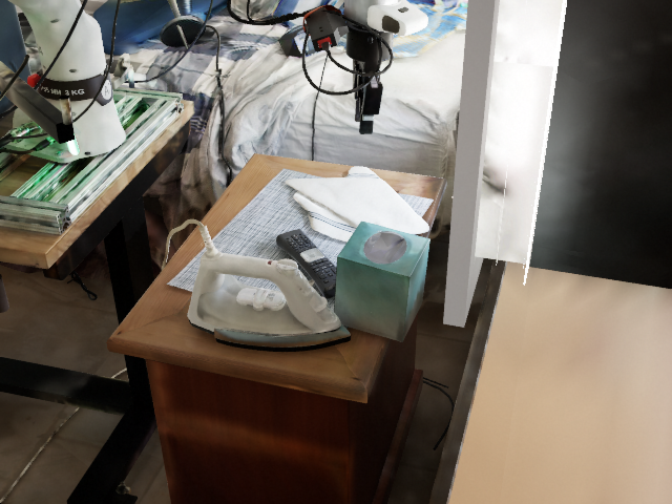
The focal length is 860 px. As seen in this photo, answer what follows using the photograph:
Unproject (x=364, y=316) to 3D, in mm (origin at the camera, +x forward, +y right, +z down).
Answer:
(1340, 45, 100)

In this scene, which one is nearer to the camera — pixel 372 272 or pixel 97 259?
pixel 372 272

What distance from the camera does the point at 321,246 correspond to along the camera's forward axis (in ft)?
5.121

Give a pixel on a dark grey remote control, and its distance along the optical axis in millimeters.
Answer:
[299,239], 1529 millimeters

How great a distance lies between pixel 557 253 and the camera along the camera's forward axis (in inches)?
50.64

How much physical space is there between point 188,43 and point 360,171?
0.753 metres

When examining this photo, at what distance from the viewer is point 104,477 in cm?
177.8

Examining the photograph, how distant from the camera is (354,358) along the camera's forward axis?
130.7 cm

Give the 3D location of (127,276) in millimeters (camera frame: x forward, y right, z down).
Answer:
(1716, -415, 49)

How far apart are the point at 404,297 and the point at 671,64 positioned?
48.6 cm

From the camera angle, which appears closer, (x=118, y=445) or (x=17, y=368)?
(x=118, y=445)

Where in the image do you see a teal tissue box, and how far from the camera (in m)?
[392, 263], 1.292 m

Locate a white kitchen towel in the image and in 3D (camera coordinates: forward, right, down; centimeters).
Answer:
[337, 203], at (166.8, 0.3, -9.4)

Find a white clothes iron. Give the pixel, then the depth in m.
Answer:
(263, 314), 1.323 m

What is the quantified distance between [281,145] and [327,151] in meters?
0.116

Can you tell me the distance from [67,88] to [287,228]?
1.505 feet

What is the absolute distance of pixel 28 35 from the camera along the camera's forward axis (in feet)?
7.726

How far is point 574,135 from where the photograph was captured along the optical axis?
1.178 m

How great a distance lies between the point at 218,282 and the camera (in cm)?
133.3

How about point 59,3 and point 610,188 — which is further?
point 59,3

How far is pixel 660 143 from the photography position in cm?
114.8
